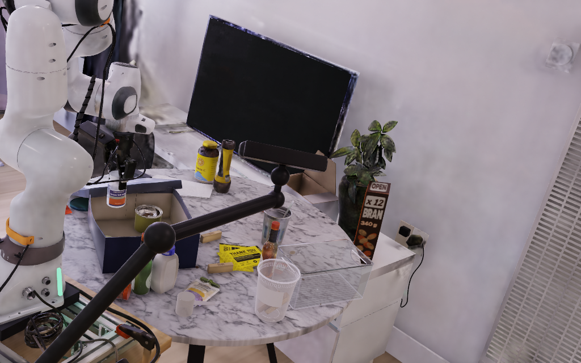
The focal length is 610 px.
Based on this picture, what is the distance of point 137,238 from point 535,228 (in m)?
1.360

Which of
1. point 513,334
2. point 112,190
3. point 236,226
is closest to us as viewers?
point 112,190

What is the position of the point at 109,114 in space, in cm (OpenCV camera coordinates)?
(-45.4, -16.7, 153.4)

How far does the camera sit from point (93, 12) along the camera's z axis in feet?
3.835

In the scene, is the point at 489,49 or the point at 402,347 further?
the point at 402,347

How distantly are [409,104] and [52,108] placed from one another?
1.690 metres

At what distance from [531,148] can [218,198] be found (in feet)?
3.841

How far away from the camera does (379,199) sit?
2.221 m

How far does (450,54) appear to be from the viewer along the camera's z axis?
2.410m

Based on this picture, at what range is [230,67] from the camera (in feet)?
9.655

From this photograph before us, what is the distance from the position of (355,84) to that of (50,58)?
153.3 centimetres

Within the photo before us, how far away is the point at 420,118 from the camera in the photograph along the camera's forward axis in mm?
2549

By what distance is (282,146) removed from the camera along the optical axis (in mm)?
2749

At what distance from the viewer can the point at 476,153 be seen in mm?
2407

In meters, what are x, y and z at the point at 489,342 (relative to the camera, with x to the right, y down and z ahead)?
(0.761, 0.614, 2.338)

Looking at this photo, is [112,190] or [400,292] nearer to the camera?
[112,190]

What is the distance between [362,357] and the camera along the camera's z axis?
2537mm
